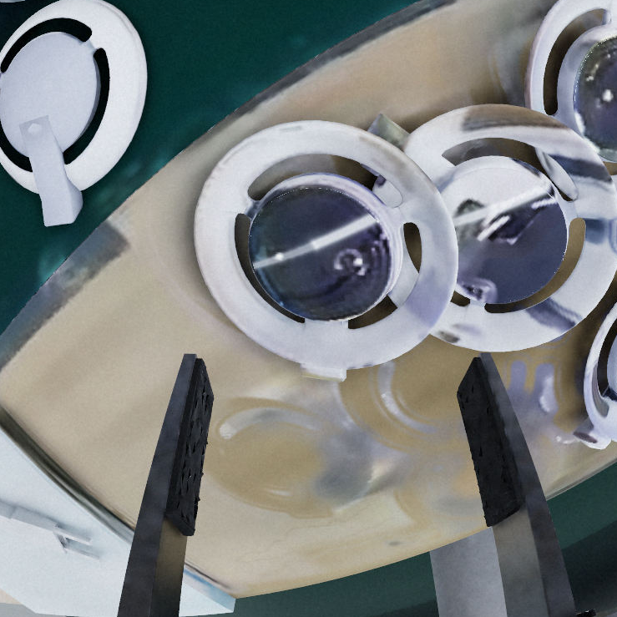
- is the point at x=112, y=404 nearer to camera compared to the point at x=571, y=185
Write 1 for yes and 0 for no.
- 0
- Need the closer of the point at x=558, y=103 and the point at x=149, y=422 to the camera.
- The point at x=558, y=103.
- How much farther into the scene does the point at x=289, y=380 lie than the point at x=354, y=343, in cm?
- Estimated 3.6 cm.
